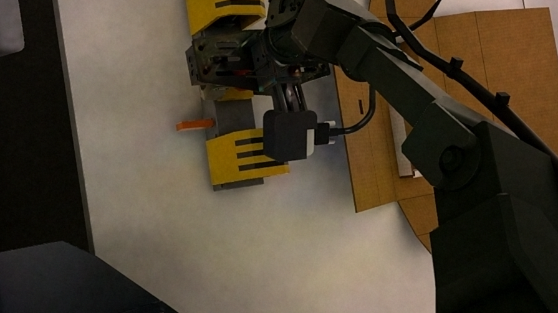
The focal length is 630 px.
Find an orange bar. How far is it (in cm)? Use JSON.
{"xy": [182, 124], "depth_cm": 68.7}
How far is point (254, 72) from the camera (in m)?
0.629
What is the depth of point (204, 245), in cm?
71.3
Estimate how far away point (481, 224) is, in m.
0.238
